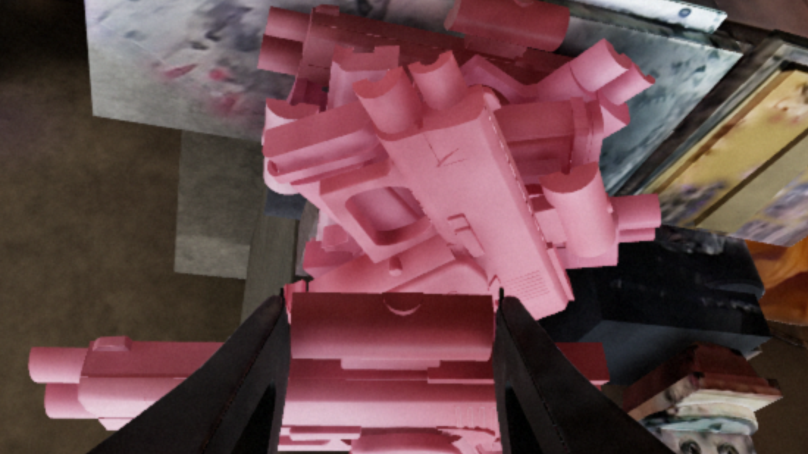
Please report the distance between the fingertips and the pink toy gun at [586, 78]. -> 136 millimetres
